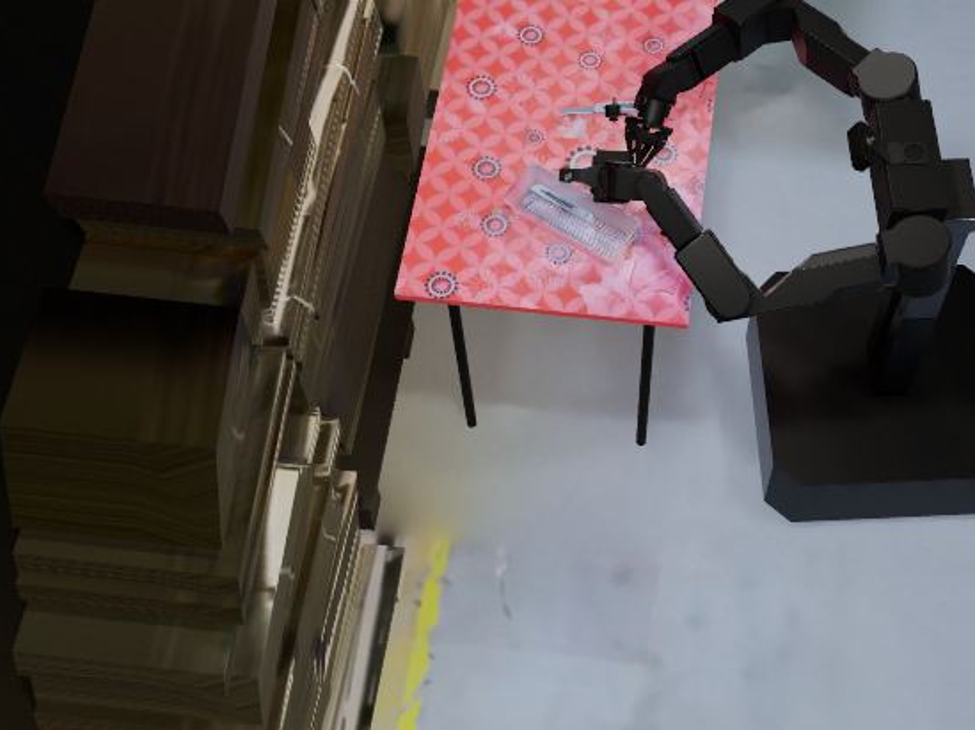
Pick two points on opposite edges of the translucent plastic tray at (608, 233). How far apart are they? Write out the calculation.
Actual span ≈ 10.6 cm
Edge pixels: (559, 233), (583, 188)
Apparent span = sqrt((583 - 559)^2 + (233 - 188)^2) = 51 px
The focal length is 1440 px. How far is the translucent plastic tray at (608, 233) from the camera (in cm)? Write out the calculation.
Distance from the camera = focal length * actual span / apparent span = 1440 * 10.6 / 51 = 299.3 cm
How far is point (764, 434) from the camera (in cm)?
356.2
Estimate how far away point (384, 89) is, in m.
3.445
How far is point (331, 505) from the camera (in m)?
3.042
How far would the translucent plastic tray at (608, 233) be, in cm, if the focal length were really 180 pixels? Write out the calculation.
Distance from the camera = focal length * actual span / apparent span = 180 * 10.6 / 51 = 37.4 cm
